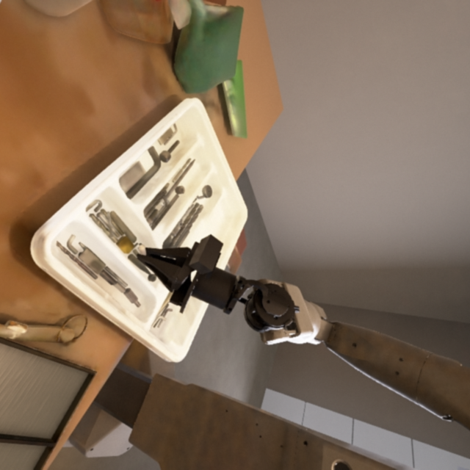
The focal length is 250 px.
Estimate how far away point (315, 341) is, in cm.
68.6
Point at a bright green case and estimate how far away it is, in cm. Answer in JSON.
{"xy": [239, 100], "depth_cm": 68.2}
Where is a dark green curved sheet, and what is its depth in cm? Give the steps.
Location: (211, 34)
Edge pixels: (177, 44), (237, 52)
Apparent size = sqrt((237 - 177)^2 + (52 - 44)^2) = 61 px
Actual size: about 12.9 cm
Depth = focal length * actual size / apparent size = 250 * 12.9 / 61 = 52.9 cm
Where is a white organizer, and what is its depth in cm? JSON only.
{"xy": [197, 131], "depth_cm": 52.2}
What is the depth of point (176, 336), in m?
0.461
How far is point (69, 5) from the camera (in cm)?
29.4
